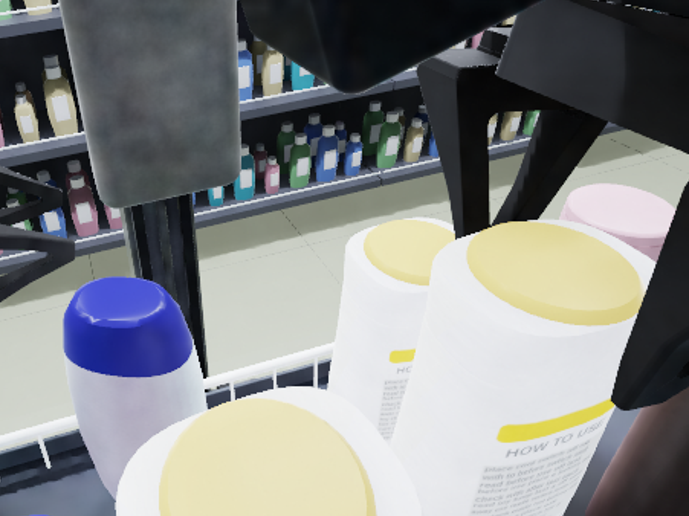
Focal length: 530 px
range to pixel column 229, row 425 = 121 mm
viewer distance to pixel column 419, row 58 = 86 mm
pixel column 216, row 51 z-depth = 492 mm
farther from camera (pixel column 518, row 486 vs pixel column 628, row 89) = pixel column 518, row 486
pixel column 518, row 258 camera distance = 178 mm
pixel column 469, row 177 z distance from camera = 183 mm
